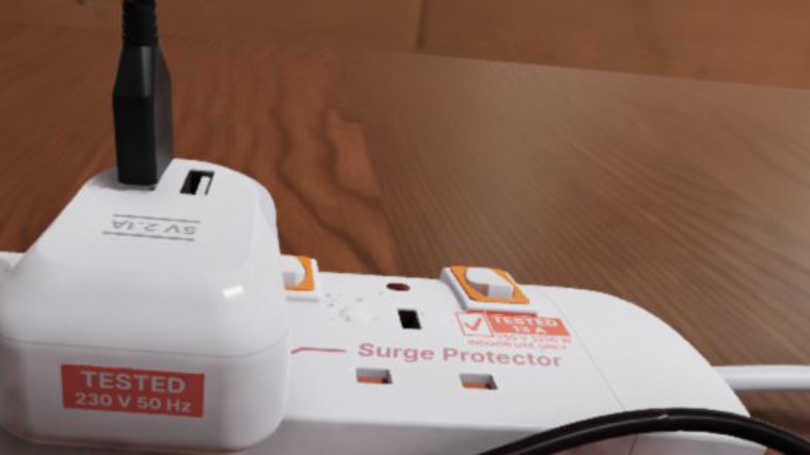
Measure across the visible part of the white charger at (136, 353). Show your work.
Actual size ≈ 4.7 cm
Opposite edges: (136, 190), (136, 448)
Size in pixels = 448 − 190 = 258 px
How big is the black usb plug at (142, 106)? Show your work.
Actual size ≈ 3.5 cm
Opposite edges: (139, 3), (145, 190)
Size in pixels = √((145 − 139)² + (190 − 3)²) = 187 px
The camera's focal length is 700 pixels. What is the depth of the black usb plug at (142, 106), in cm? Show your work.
Distance from the camera = focal length × actual size ÷ size in pixels = 700 × 3.5 ÷ 187 = 13.1 cm
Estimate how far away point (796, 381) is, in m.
0.172
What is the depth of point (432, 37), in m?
0.566
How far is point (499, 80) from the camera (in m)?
0.513
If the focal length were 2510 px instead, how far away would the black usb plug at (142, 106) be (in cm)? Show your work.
Distance from the camera = focal length × actual size ÷ size in pixels = 2510 × 3.5 ÷ 187 = 47.0 cm
